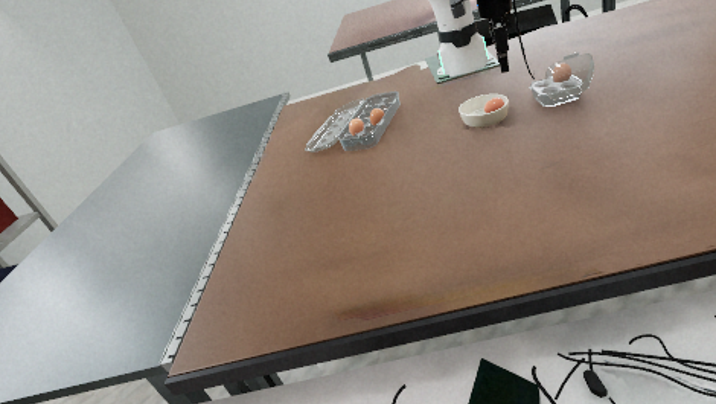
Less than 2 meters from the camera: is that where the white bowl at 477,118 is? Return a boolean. True
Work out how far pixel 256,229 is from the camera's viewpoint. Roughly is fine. 0.97 meters.
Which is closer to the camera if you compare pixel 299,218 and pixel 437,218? Pixel 437,218.
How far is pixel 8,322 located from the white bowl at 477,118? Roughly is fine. 1.12 meters.
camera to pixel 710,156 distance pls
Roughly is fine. 0.71 meters.
